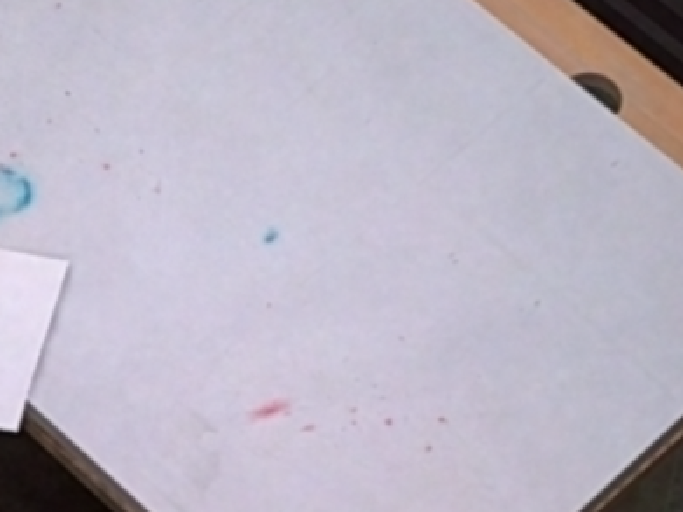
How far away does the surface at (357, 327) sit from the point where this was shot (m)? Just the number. 2.86
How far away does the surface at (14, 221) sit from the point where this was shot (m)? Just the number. 2.90
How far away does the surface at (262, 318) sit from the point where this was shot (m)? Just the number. 2.86
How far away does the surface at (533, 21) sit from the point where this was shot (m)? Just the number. 3.03
